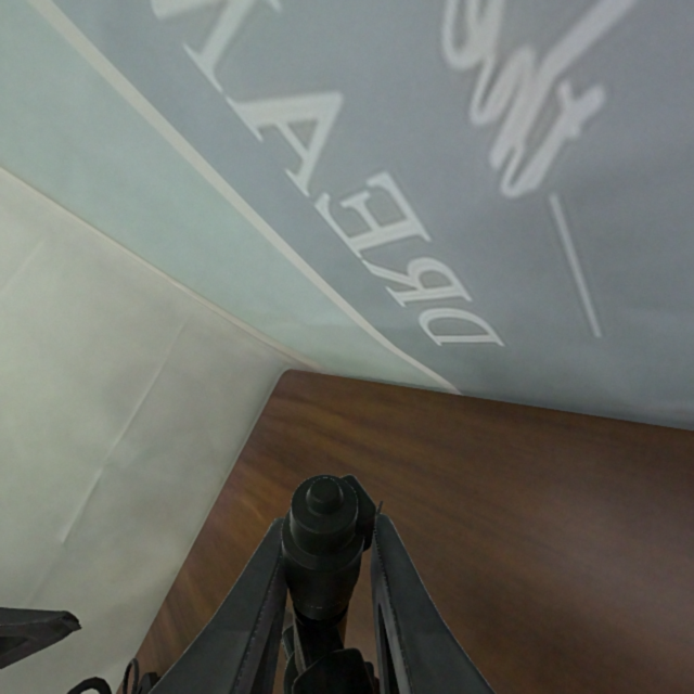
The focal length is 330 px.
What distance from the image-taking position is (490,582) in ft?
0.768

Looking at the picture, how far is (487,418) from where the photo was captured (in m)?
0.295

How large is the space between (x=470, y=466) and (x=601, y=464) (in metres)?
0.092

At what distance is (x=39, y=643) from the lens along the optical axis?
16.3 cm

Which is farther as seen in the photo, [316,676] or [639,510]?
[639,510]

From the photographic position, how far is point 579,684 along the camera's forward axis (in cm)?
18.5

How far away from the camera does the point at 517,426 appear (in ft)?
0.901

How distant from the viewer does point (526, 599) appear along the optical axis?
0.217 meters

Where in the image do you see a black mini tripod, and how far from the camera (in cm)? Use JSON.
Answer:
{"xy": [315, 570], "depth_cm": 6.7}

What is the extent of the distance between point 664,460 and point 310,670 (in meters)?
0.248

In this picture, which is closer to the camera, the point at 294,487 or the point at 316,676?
the point at 316,676

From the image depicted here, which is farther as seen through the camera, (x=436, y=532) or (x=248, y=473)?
(x=248, y=473)

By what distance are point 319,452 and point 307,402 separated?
8.8 cm

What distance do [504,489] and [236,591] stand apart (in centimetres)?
25.0

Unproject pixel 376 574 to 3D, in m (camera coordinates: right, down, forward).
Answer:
(0.007, 0.054, 0.078)

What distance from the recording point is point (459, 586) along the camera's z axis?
245 mm

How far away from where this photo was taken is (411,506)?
0.300 metres

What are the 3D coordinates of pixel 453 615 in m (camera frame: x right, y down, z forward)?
(0.078, 0.195, 0.238)
